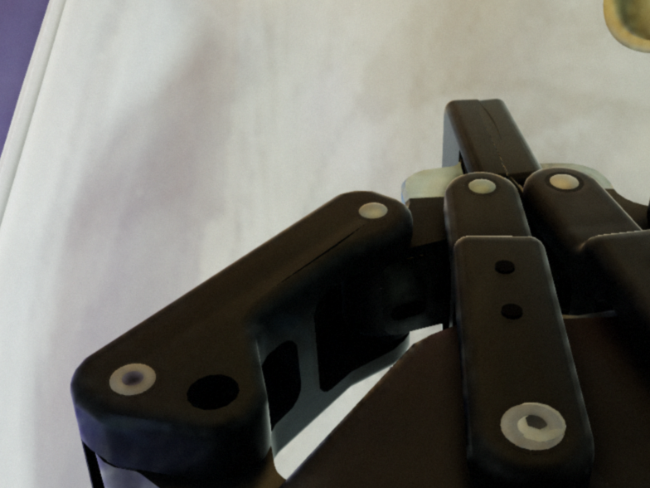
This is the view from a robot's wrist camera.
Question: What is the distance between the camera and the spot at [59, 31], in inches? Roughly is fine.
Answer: 36 inches

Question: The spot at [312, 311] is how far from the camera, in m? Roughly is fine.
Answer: 0.11 metres

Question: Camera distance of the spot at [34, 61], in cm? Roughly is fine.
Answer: 90 centimetres

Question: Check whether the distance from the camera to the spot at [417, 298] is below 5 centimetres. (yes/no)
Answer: no

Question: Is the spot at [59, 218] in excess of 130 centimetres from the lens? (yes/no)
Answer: no

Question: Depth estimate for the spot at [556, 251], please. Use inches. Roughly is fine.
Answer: 5 inches

